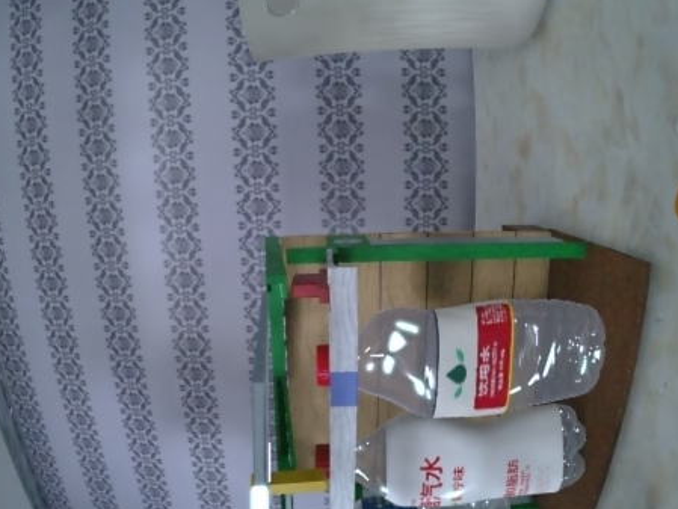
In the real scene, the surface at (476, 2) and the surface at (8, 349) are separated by 99.3 cm, point to point.
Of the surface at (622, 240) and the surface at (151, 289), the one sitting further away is the surface at (151, 289).
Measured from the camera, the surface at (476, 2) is 40.1 cm away.
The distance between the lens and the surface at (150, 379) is 81.3 cm.
